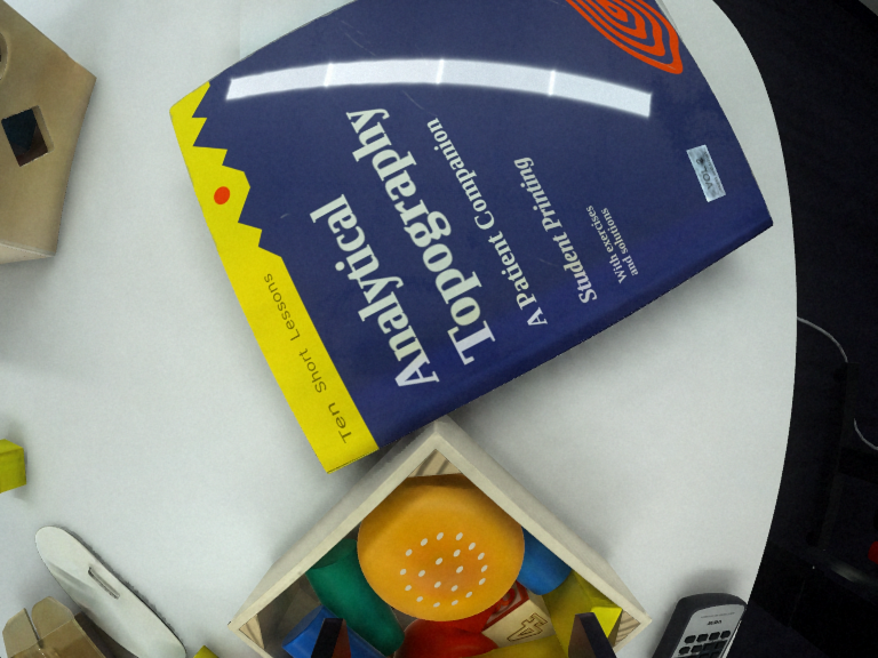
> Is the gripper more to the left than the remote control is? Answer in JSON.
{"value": true}
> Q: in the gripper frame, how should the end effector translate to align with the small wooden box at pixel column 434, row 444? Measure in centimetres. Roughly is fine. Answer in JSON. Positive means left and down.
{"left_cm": 1, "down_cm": -6}
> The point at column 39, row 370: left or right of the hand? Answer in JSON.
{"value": "left"}
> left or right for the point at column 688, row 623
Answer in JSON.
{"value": "right"}
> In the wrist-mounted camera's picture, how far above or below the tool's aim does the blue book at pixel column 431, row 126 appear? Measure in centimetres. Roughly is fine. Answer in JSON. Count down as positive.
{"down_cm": -18}
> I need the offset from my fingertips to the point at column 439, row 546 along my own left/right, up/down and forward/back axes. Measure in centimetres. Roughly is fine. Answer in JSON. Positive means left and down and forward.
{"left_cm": 1, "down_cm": -2, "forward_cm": 3}
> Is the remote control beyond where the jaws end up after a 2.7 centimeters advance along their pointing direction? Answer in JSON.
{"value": true}
